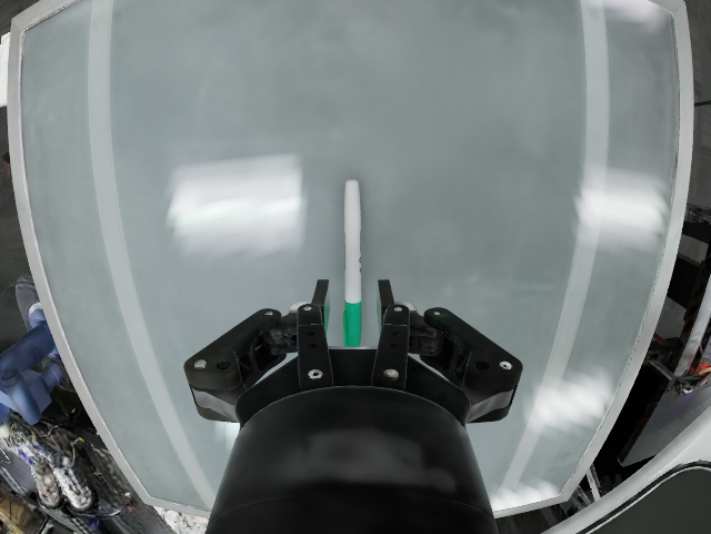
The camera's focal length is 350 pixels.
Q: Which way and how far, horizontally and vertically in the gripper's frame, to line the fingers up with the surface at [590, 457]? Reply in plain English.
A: Aligning the claw with the surface at [590, 457] in the tool frame takes 316mm right and 268mm down.
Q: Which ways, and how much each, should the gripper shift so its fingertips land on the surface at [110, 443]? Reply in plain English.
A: Using the gripper's own axes, the move from the fingertips to the surface at [110, 443] is 318mm left, 241mm down and 37mm forward.
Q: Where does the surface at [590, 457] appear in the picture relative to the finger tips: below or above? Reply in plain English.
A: In the picture, the surface at [590, 457] is below the finger tips.
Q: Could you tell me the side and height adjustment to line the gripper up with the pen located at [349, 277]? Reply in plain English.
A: The end effector points straight at the pen located at [349, 277] after shifting 3mm left and 1mm up.
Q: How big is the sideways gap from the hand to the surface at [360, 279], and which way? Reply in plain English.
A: The lateral offset of the surface at [360, 279] from the gripper fingertips is 5mm right.
